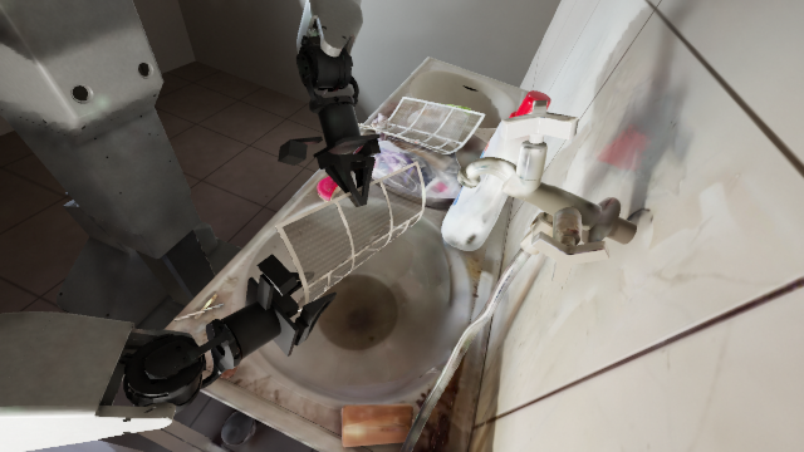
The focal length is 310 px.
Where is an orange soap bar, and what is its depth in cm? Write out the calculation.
Pixel: (401, 419)
Opposite edges: (377, 404), (378, 444)
Size in pixels = √((378 − 377)² + (444 − 404)²) = 40 px
Physical size ≈ 5.3 cm
Distance from the camera = focal length × physical size ÷ size in pixels = 310 × 5.3 ÷ 40 = 41.1 cm
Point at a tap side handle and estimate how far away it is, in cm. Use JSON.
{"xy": [591, 252], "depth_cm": 24.1}
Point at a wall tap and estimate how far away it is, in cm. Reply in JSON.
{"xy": [520, 181], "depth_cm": 28.8}
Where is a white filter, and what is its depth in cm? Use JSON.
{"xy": [429, 118], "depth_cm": 92.1}
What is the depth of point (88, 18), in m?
0.485
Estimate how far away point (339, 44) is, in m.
0.446
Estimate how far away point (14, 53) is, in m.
0.448
